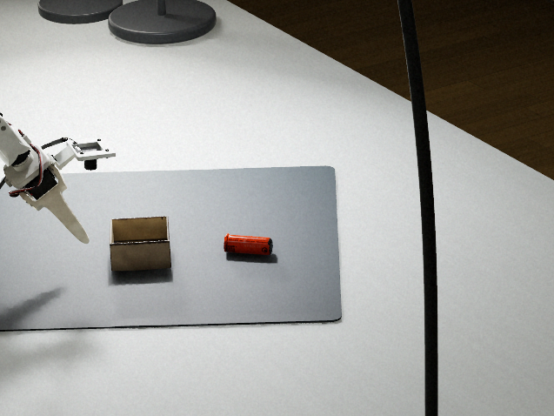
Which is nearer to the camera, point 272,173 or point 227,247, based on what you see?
point 227,247

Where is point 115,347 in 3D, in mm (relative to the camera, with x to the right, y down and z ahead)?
(-165, 142, 2368)

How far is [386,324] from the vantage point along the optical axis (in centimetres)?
239.4

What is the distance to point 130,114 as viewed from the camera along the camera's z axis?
2.931 meters

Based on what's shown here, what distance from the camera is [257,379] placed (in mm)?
2297

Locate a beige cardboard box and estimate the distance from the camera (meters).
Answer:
(151, 250), 2.513 meters

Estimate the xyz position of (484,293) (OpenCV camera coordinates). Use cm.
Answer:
(22.0, 9.1, 244.9)

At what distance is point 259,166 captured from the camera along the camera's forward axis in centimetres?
277.0

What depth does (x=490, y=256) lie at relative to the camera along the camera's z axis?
252.9 centimetres

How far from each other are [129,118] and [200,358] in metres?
0.643

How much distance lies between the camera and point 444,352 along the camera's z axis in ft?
7.662

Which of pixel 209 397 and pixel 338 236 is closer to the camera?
pixel 209 397

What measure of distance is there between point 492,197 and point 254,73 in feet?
1.632

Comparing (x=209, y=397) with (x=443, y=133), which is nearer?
(x=209, y=397)

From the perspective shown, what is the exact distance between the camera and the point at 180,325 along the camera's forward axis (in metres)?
2.403

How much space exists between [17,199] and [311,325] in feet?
1.552

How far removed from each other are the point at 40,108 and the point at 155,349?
26.77 inches

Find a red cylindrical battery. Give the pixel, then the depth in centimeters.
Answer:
[233, 244], 254.1 centimeters

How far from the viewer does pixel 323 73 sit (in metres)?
3.037
